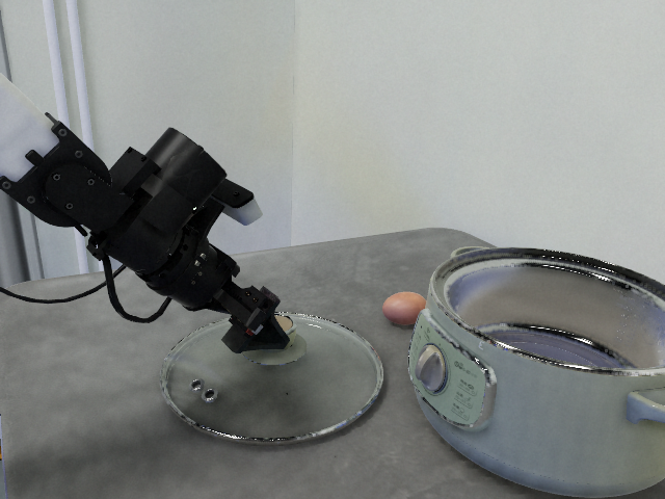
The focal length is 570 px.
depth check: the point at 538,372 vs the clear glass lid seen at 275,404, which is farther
The clear glass lid seen at 275,404.
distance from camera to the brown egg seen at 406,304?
0.709 meters.
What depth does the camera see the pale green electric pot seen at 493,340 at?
0.440 meters.
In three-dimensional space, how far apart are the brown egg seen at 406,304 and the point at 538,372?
0.293 meters.
